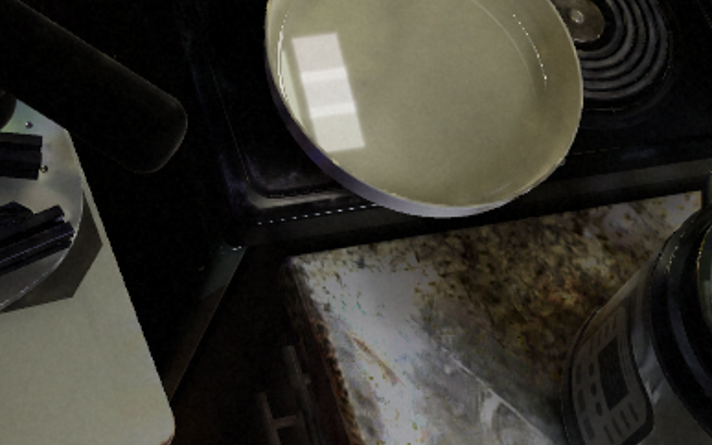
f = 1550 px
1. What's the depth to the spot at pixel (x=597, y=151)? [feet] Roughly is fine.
The camera is 5 feet from the spot at pixel (x=597, y=151).
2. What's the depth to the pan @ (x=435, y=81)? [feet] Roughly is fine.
The camera is 4 feet from the pan @ (x=435, y=81).
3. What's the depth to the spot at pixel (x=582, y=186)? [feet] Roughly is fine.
The camera is 5 feet from the spot at pixel (x=582, y=186).
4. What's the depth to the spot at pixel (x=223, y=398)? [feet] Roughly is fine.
The camera is 5 feet from the spot at pixel (x=223, y=398).
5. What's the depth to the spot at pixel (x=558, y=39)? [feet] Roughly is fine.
The camera is 5 feet from the spot at pixel (x=558, y=39).
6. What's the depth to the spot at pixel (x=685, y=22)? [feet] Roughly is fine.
The camera is 5 feet from the spot at pixel (x=685, y=22).
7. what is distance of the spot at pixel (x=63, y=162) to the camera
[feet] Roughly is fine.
The spot at pixel (x=63, y=162) sits about 4 feet away.
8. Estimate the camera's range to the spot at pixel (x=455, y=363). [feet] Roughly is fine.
About 4 feet from the camera.
